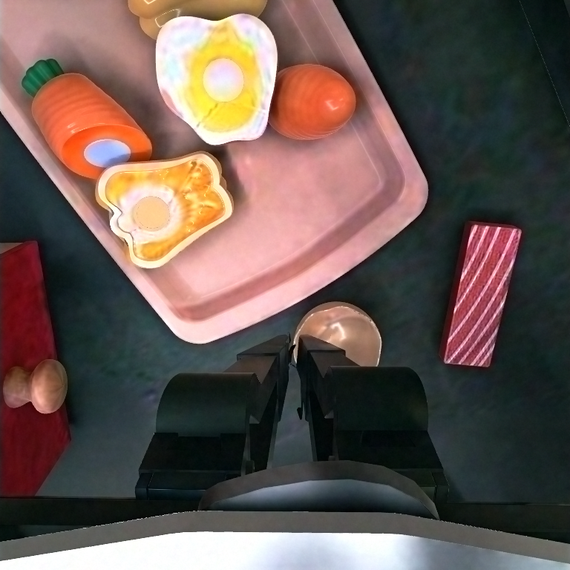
The orange yellow toy food at (153, 206) appears at a camera distance of 239mm.
Comparing point (128, 272) with the orange toy carrot at (93, 122), the object at greater depth is point (128, 272).
The small orange food at (310, 96) has a depth from the camera of 214mm.
The estimated depth of point (522, 377) from the camera is 293mm.
Depth-wise, point (42, 263) exceeds point (228, 460) by 170mm.
